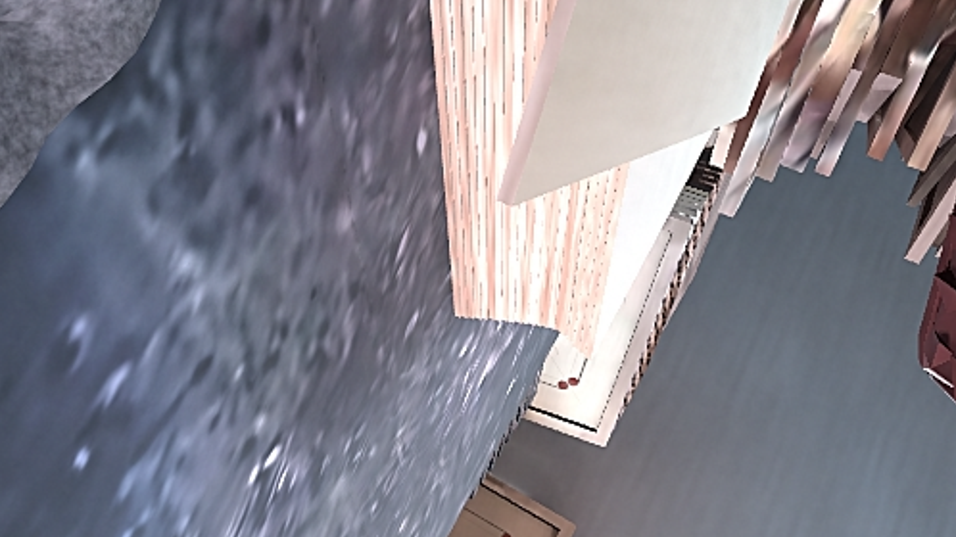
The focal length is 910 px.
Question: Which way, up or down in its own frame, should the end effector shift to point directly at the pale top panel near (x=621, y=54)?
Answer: down

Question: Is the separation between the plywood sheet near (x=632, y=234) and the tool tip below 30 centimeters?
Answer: no

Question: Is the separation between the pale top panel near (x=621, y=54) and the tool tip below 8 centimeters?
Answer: no

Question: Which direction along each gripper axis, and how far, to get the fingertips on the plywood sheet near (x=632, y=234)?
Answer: 10.5 centimeters to the right / 14.8 centimeters down / 32.2 centimeters forward

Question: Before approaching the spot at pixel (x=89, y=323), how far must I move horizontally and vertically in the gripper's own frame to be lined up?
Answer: 7.7 centimeters to the left / 7.5 centimeters down

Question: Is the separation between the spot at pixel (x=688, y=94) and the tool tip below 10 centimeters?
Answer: no

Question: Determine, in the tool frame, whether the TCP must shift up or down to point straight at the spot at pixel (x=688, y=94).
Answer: down

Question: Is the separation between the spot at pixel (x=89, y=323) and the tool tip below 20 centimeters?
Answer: yes

